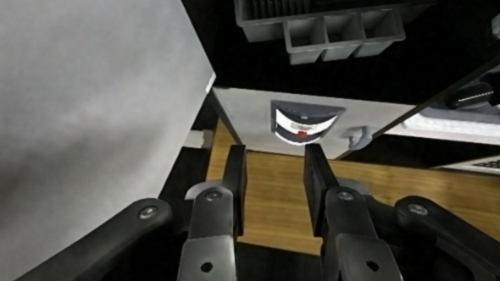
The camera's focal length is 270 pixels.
shift to point the gripper at the spot at x=316, y=8 (cm; positive means right and up) = [6.1, 7.2]
closest to claw, the spot at x=47, y=105 or the spot at x=243, y=19 = spot at x=47, y=105
the spot at x=316, y=8 observed depth (cm) = 37.0
